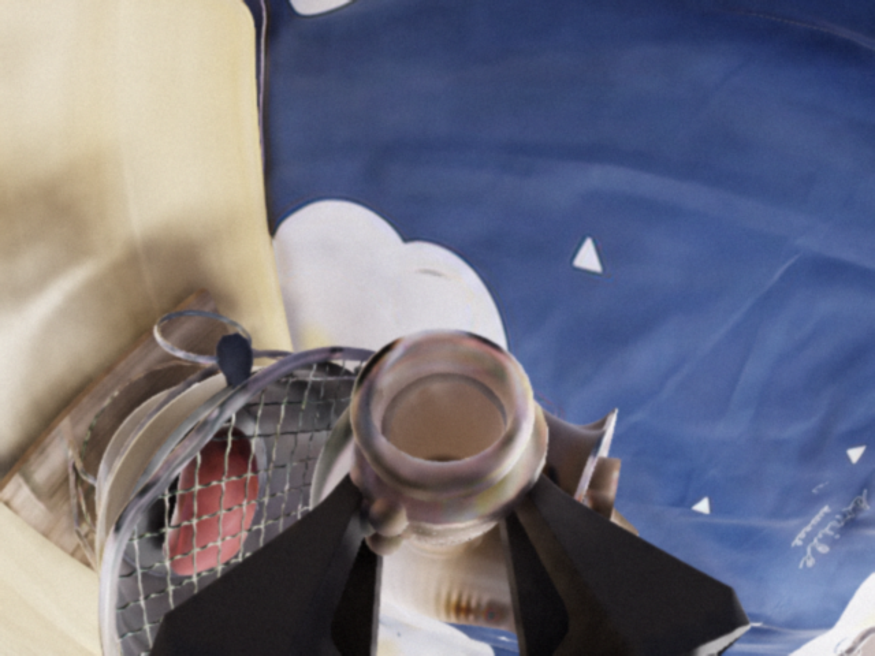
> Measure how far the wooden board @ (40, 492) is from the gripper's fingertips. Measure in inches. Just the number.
10.1
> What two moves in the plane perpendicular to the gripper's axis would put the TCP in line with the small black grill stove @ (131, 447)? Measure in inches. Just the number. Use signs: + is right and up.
-5.2, -0.9
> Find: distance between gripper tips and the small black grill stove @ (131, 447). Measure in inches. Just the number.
5.3
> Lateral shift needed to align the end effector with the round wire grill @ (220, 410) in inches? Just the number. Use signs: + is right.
-2.9
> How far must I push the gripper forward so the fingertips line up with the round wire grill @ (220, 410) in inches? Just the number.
0.7
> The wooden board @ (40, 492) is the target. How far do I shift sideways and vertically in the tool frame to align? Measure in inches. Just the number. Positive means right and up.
-9.7, -2.9
